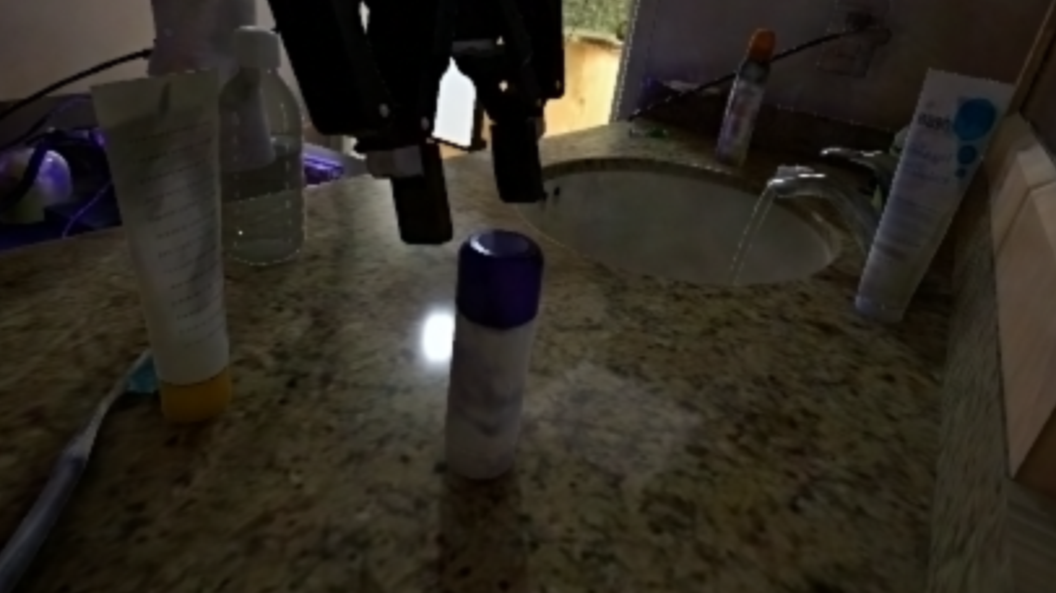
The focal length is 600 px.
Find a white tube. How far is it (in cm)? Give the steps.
Position in the image: (937, 157)
Opposite edges: (866, 298), (972, 78)
Size in pixels = sqrt((972 - 866)**2 + (298 - 78)**2) = 244 px
Real size ~ 17.9 cm
Depth = focal length * real size / size in pixels = 600 * 17.9 / 244 = 44.0 cm
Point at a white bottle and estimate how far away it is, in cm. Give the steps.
Position in the image: (492, 438)
Opposite edges: (447, 390), (522, 400)
Size in pixels = sqrt((522 - 447)**2 + (400 - 390)**2) = 76 px
Real size ~ 3.4 cm
Depth = focal length * real size / size in pixels = 600 * 3.4 / 76 = 26.8 cm
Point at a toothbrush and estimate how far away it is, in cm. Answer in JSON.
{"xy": [6, 563], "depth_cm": 20.3}
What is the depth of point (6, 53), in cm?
116.9
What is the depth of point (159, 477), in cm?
25.7
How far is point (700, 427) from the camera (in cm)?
33.4
